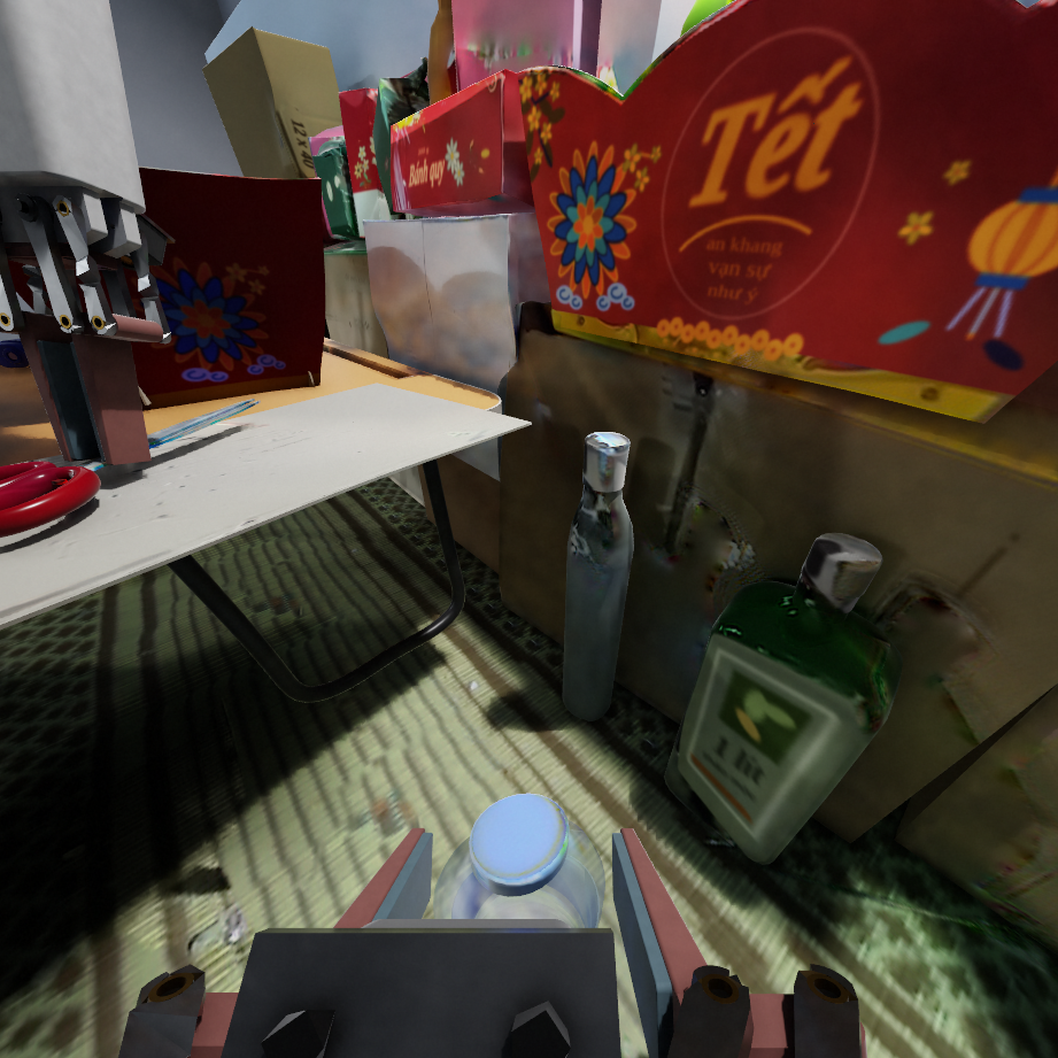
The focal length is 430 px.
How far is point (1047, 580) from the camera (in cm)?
21.8
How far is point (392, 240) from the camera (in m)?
0.472
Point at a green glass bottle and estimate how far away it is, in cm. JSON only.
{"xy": [769, 765], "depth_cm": 28.5}
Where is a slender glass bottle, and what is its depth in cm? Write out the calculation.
Position in the image: (589, 579)
Edges: (565, 600), (624, 607)
Size in the image = √((624 − 565)² + (607 − 600)²) = 59 px
Real size ≈ 4.9 cm
Distance from the camera = focal length × real size ÷ size in the image = 430 × 4.9 ÷ 59 = 35.7 cm
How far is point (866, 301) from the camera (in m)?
0.206
